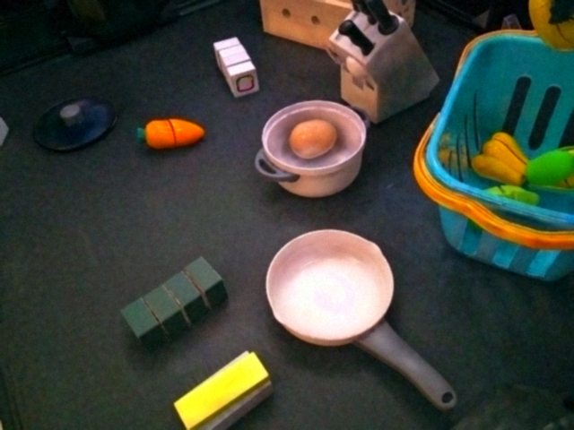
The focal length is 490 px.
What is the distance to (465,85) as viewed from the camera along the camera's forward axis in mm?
477

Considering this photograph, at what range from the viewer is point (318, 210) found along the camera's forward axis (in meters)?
0.55

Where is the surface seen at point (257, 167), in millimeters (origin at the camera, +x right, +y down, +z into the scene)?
(-32, -52, 534)

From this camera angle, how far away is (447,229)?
1.528 feet

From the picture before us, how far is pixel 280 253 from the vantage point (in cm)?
47.5

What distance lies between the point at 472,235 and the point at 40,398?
1.450ft

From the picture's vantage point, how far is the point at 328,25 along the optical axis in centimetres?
71.8

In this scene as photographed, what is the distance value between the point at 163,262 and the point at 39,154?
0.27 metres

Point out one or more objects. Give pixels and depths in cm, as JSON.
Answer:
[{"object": "white toy frying pan", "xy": [352, 272], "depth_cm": 48.9}, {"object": "white segmented block", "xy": [239, 73], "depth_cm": 67.1}, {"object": "smooth oval toy", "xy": [310, 140], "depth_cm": 56.8}]

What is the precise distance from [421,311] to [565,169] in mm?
195

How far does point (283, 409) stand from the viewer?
415 millimetres

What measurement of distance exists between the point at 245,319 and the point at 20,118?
1.589ft

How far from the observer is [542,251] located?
0.49 meters

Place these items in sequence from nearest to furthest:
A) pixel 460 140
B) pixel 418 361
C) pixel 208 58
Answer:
pixel 418 361, pixel 460 140, pixel 208 58

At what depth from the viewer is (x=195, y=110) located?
0.69 metres

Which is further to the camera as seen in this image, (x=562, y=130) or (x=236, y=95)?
(x=236, y=95)

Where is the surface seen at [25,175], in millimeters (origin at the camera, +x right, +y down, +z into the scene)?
(-337, -51, 632)

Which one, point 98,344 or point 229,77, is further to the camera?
point 229,77
